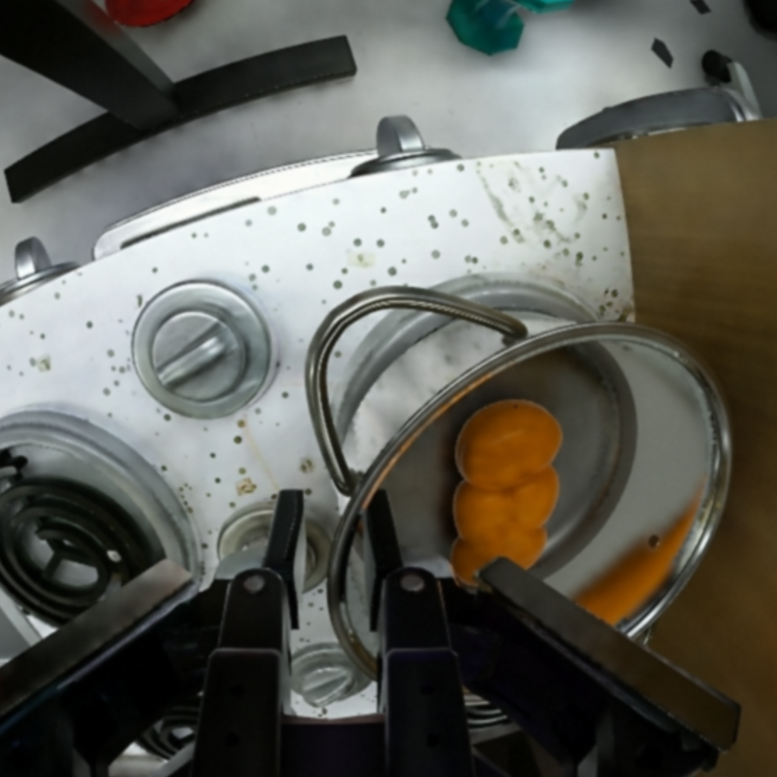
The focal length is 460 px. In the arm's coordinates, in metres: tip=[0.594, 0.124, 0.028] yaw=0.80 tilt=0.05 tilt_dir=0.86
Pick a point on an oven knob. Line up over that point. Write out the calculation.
Oven knob: at (404, 142)
Going straight down, the gripper lands at: (329, 448)
Gap right in the image ~ 0.032 m
Gap up in the image ~ 0.122 m
Image right, in the arm's axes = (cos(yaw), sin(yaw)) = (cos(0.80), sin(0.80)) = (0.697, 0.717)
Image up, in the arm's axes = (-sin(yaw), cos(yaw)) = (-0.717, 0.697)
Move = gap right * image right + gap up * image up = 0.032 * (0.697, 0.717) + 0.122 * (-0.717, 0.697) = (-0.065, 0.108) m
Target = tip + move = (0.594, 0.124) + (-0.065, 0.108) = (0.529, 0.232) m
Length of the move = sqrt((-0.065)**2 + 0.108**2) = 0.126 m
Lined up already (within 0.02 m)? 0.126 >= 0.02, so no
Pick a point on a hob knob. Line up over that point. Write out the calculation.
Hob knob: at (202, 343)
Going straight down, the gripper lands at: (329, 448)
Gap right in the image ~ -0.042 m
Gap up in the image ~ 0.046 m
Image right, in the arm's axes = (cos(yaw), sin(yaw)) = (cos(0.80), sin(0.80)) = (0.697, 0.717)
Image up, in the arm's axes = (-sin(yaw), cos(yaw)) = (-0.717, 0.697)
Move = gap right * image right + gap up * image up = -0.042 * (0.697, 0.717) + 0.046 * (-0.717, 0.697) = (-0.062, 0.002) m
Target = tip + move = (0.594, 0.124) + (-0.062, 0.002) = (0.532, 0.126) m
Length of the move = sqrt((-0.062)**2 + 0.002**2) = 0.062 m
Lined up already (within 0.02 m)? 0.062 >= 0.02, so no
